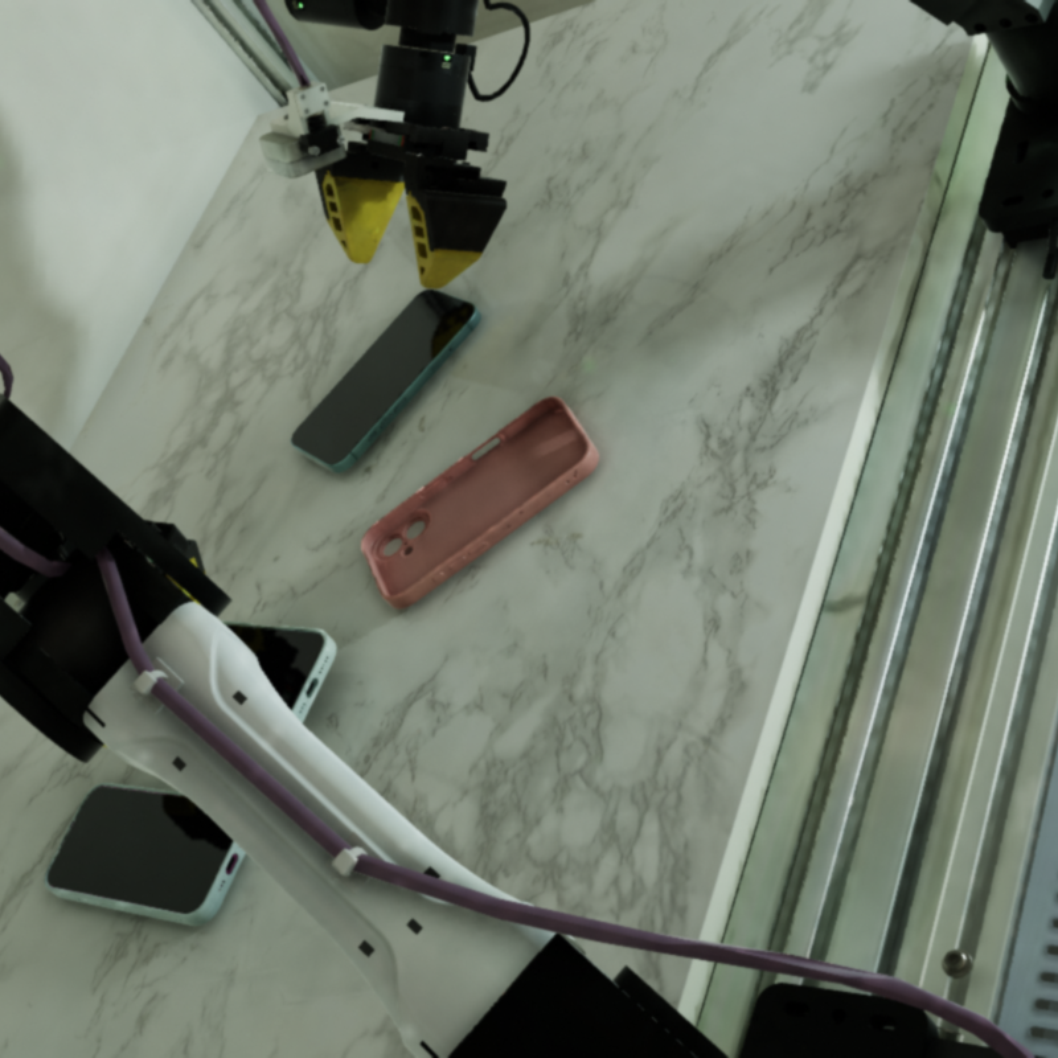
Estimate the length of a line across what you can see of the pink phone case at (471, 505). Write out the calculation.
Physical span ~ 15.3 cm
Endpoints: (374, 577), (581, 425)
Span in pixels = sqrt((581 - 374)**2 + (577 - 425)**2) = 257 px
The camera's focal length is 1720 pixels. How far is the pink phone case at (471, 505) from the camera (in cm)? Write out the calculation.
Distance = focal length * physical span / span in pixels = 1720 * 15.3 / 257 = 102.4 cm
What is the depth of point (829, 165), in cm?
101.1
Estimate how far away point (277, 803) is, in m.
0.611
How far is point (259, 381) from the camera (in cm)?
127.8
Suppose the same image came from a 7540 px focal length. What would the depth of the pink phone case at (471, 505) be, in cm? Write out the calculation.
Distance = focal length * physical span / span in pixels = 7540 * 15.3 / 257 = 448.9 cm
